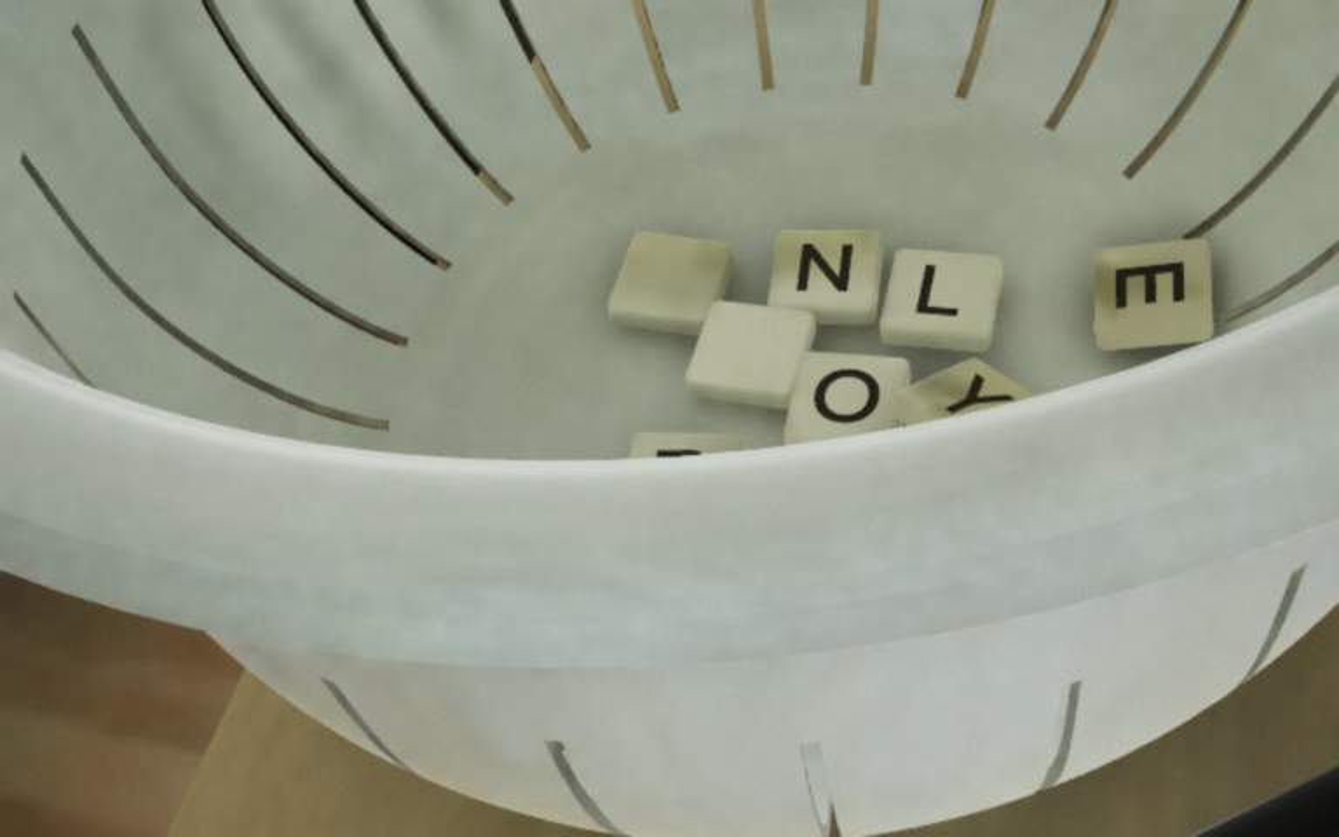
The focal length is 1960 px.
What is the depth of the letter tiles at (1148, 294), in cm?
32.1
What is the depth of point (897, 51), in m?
0.373
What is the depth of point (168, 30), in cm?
32.2
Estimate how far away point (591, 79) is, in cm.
37.6
